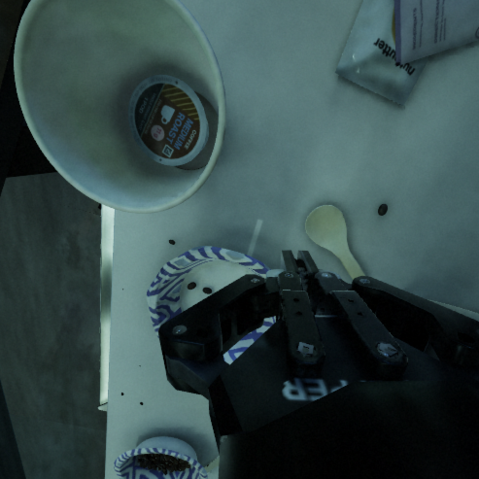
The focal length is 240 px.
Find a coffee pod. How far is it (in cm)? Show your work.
Position in the image: (164, 108)
Edges: (139, 147), (195, 92)
Apparent span = √((195 - 139)² + (147 - 92)²) = 78 px
Actual span ≈ 5.0 cm
Depth = focal length · actual span / apparent span = 240 · 5.0 / 78 = 15.4 cm
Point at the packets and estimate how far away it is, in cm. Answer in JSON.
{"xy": [369, 34], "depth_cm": 17.1}
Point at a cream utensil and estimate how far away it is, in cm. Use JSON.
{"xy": [325, 225], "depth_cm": 23.6}
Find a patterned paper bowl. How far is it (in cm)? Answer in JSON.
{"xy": [144, 476], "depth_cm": 41.9}
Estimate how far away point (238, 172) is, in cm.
21.8
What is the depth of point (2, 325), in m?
1.412
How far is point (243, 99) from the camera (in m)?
0.194
